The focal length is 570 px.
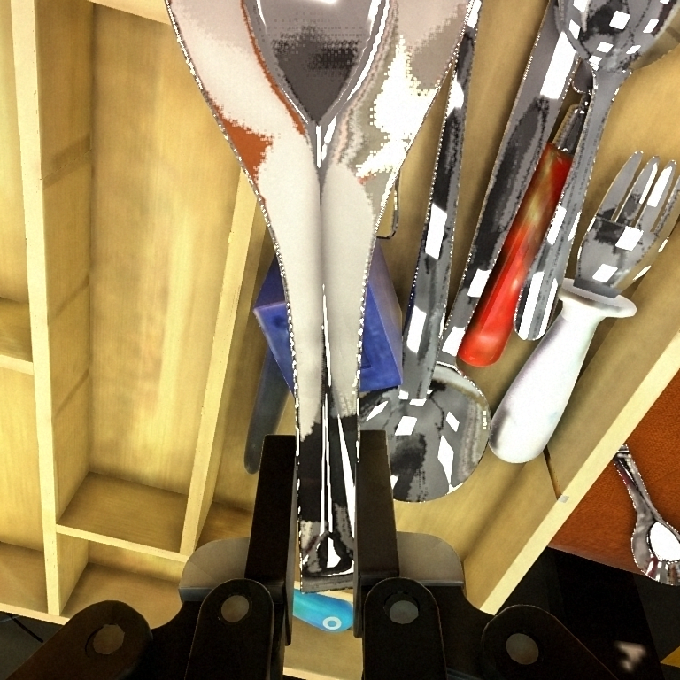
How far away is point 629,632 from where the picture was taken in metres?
0.556

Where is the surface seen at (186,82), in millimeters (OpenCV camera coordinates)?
(-50, -84, 188)

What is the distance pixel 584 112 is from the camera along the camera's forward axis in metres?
0.175

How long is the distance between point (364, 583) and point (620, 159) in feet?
0.529

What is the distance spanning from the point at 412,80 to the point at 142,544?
0.820 ft

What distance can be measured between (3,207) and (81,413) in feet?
0.316

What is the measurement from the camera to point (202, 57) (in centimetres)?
8.5

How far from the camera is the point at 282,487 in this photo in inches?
4.52

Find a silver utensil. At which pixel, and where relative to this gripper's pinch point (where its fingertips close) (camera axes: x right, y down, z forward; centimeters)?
[414,386], offset (3.2, -1.1, 9.7)

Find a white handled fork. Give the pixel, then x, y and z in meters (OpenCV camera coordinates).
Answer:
(517, 435), at (0.074, 0.040, 0.238)

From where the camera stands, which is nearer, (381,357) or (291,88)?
(291,88)

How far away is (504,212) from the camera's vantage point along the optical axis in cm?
19.0

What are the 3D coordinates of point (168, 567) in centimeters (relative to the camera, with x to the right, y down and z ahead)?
(-10.1, 13.4, 33.7)

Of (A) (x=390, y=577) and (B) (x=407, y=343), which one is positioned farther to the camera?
(B) (x=407, y=343)

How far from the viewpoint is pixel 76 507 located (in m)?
0.278

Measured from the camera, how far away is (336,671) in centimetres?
32.6

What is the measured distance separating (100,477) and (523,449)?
0.209m

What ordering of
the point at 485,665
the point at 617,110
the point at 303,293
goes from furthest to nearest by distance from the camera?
1. the point at 617,110
2. the point at 303,293
3. the point at 485,665

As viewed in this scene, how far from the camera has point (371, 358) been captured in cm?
18.6
